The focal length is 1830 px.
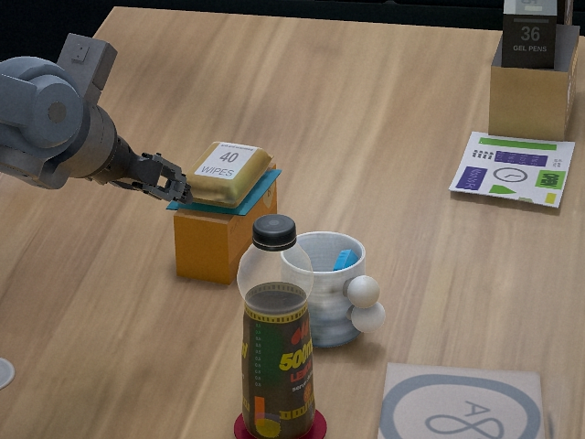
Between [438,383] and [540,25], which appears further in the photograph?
[540,25]

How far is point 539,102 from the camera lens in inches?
91.21

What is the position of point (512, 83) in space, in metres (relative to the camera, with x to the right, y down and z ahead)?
(0.279, -0.172, 2.313)

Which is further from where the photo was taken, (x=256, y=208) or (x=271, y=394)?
(x=256, y=208)

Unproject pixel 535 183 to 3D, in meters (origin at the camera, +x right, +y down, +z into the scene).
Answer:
(0.297, -0.044, 2.235)

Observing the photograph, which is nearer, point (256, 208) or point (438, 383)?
point (438, 383)

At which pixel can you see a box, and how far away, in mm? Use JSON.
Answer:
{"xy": [529, 20], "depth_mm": 2268}

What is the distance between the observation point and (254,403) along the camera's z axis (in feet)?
5.79

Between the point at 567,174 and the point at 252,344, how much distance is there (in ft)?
2.19

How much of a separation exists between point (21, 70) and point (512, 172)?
0.84m

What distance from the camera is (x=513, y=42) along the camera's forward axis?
7.497 ft

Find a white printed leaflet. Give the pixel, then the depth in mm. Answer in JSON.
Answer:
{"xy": [539, 164], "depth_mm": 2284}

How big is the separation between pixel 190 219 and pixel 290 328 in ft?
1.11

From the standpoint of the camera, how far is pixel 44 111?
1.59 metres

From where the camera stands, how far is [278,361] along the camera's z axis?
1.74m

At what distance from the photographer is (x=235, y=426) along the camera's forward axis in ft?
5.94

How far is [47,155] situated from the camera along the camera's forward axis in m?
1.62

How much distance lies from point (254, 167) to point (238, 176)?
3.5 centimetres

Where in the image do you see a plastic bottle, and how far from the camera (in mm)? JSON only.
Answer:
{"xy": [290, 397], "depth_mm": 1753}

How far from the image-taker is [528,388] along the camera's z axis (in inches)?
73.20
